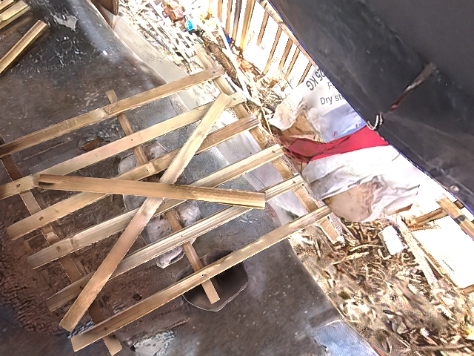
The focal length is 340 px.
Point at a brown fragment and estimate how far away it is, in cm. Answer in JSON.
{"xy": [91, 142], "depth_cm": 78.2}
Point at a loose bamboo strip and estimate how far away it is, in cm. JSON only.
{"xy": [109, 261], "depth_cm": 58.9}
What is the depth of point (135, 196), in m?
0.67
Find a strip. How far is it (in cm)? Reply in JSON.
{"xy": [106, 187], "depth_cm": 62.3}
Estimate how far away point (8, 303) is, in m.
0.63
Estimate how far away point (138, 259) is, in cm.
60.4
